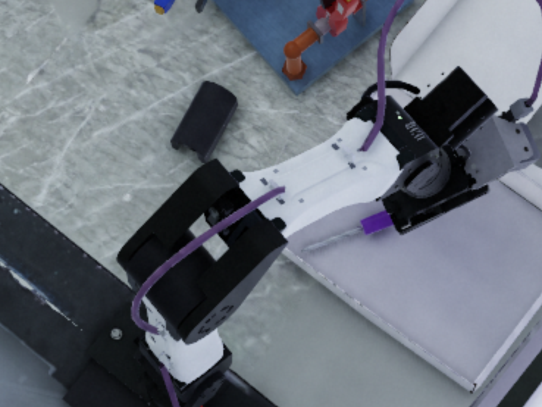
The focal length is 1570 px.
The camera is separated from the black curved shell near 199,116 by 1.7 m.
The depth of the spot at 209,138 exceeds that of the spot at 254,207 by 0.5 m.
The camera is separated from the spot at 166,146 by 1.7 m.
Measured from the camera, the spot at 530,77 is 1.7 m away.
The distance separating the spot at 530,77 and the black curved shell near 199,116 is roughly 0.4 m.
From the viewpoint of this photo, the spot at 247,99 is 1.7 m away.
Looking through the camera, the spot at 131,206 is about 1.7 m away.
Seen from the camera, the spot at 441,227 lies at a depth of 1.7 m.
